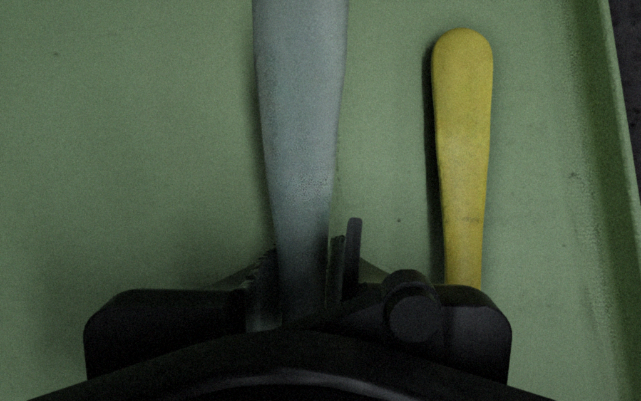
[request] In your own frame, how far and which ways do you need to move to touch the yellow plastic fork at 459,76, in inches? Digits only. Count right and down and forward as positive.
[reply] [+2.2, -2.3, +1.7]
